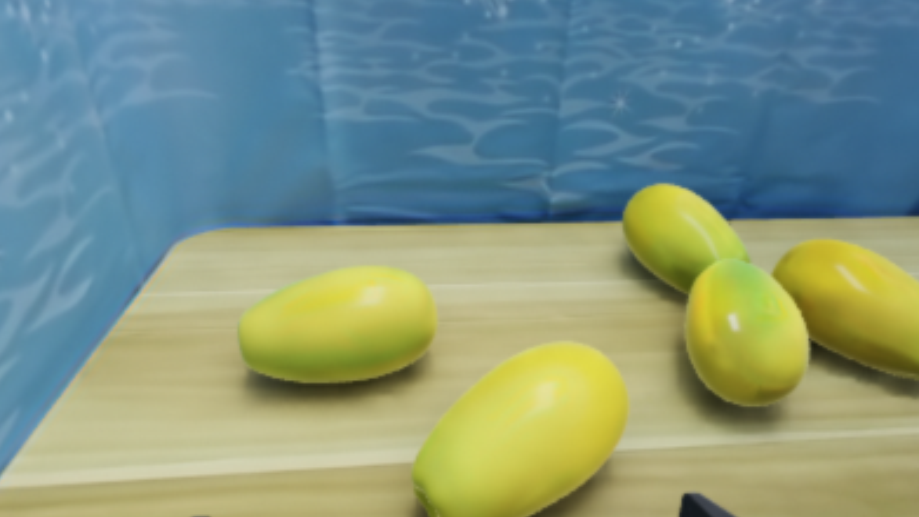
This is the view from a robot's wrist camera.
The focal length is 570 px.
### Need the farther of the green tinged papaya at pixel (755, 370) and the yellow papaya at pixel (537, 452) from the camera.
The green tinged papaya

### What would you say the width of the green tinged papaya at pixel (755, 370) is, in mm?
85 mm

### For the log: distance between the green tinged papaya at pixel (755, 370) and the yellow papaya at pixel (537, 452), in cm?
14 cm

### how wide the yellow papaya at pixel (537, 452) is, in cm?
6 cm

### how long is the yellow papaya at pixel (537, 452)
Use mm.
106 mm

